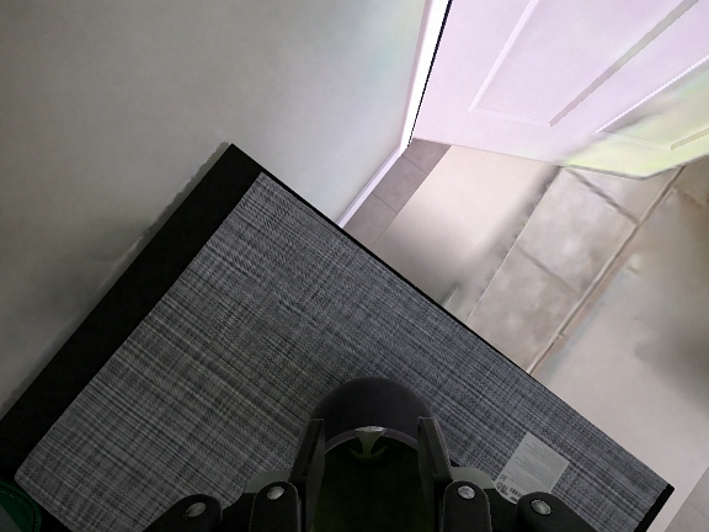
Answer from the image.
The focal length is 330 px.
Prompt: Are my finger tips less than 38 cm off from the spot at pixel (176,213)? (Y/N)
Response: Y

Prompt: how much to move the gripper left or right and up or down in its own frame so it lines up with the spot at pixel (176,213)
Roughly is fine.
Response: Left: 18 cm / up: 10 cm

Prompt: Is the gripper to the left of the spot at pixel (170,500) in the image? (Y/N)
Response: N

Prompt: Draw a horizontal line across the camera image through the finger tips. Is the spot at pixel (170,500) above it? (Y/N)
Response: N

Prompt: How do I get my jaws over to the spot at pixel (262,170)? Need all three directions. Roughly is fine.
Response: Left: 10 cm / up: 14 cm / forward: 18 cm

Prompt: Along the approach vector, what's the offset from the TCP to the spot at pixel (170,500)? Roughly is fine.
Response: 13 cm

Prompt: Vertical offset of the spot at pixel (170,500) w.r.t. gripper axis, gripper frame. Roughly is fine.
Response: Down: 14 cm

